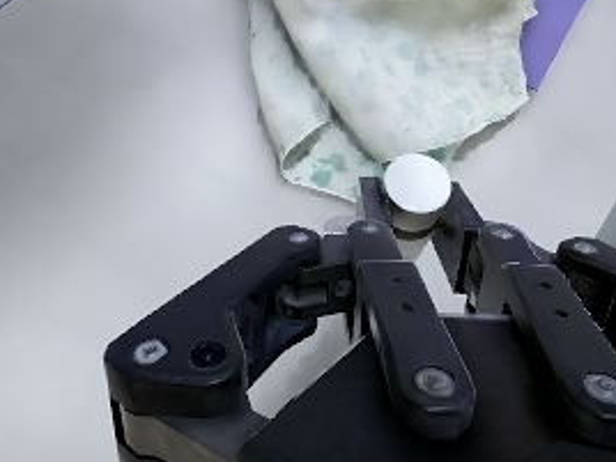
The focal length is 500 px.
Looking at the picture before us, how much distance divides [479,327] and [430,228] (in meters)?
0.067

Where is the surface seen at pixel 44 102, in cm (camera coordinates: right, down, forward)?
(-15.5, -7.7, 28.9)

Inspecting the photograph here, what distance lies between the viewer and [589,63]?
12.67 inches

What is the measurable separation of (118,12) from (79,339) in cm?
19.5

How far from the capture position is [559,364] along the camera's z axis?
0.260 ft

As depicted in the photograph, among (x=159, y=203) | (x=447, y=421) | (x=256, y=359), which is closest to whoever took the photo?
(x=447, y=421)

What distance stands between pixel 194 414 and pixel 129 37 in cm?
27.1

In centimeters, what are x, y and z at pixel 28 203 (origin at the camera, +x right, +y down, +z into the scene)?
(-16.3, -1.7, 29.1)

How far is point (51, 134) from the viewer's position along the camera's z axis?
290 millimetres

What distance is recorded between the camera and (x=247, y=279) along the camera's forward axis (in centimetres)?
10.6

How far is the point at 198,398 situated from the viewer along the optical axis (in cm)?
8.1

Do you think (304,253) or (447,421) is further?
(304,253)

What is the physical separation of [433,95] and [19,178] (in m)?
0.249

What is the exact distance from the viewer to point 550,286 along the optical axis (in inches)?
3.91

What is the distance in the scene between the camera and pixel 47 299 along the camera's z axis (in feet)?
0.963

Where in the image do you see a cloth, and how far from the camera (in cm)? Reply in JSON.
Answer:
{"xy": [366, 28], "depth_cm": 28.5}

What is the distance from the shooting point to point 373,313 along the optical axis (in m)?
0.091

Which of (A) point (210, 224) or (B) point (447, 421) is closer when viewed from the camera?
(B) point (447, 421)
